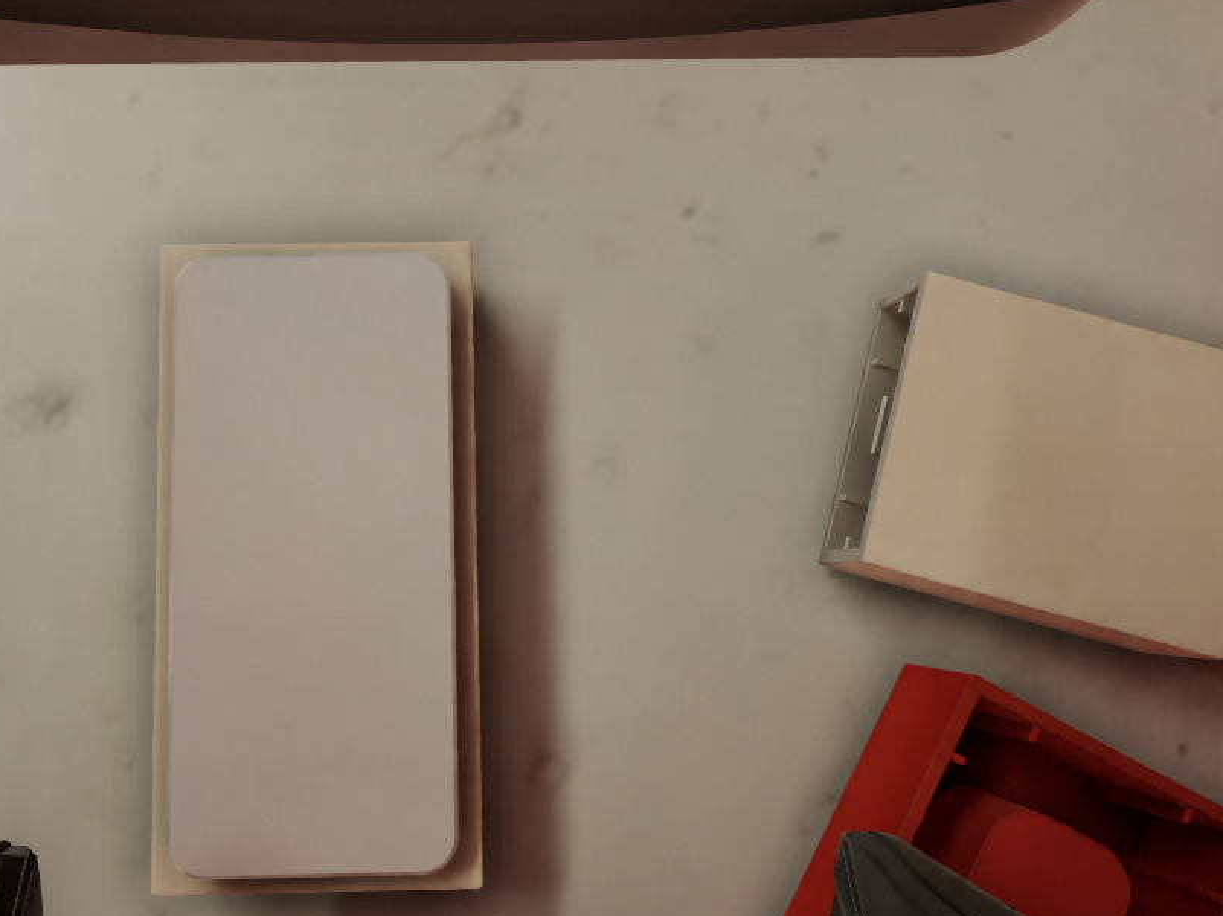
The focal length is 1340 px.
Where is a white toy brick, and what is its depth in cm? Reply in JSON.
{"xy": [982, 421], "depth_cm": 13.9}
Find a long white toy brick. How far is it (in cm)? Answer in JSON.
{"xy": [276, 694], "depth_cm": 12.6}
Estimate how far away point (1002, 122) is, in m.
0.160
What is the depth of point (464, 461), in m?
0.134
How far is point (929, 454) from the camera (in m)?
0.138
